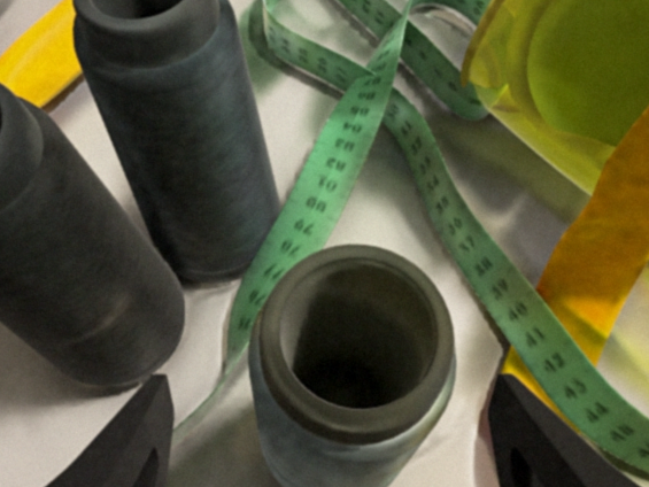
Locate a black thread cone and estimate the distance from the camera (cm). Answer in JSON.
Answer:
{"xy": [39, 211], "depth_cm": 11.5}

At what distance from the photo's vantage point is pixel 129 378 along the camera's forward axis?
0.194 meters

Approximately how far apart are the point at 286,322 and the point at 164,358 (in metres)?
0.121

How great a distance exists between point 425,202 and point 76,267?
0.475 ft

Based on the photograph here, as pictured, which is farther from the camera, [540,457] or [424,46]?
[424,46]

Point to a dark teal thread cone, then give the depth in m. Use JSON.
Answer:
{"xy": [190, 76], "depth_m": 0.131}

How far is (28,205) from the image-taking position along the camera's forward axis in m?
0.113

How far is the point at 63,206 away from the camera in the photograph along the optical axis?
0.398ft

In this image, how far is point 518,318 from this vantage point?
20.7cm

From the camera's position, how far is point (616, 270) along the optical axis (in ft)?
0.655

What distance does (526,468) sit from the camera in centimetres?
11.8

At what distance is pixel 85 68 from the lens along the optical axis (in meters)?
0.133

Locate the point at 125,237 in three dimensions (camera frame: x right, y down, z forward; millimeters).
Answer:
(-53, -2, 153)

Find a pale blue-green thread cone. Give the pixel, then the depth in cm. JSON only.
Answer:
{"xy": [314, 377], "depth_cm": 15.8}

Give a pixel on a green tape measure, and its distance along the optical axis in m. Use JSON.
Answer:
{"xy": [453, 215], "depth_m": 0.223}

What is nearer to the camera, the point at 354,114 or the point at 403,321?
the point at 403,321

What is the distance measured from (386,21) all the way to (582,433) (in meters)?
0.189

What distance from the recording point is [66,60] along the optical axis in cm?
24.5

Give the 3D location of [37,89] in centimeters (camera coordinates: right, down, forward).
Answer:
(-11.9, -6.4, 23.8)

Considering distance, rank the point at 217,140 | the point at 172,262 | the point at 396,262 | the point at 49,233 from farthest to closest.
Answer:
the point at 172,262 > the point at 217,140 > the point at 49,233 > the point at 396,262

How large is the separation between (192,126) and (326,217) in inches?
3.15
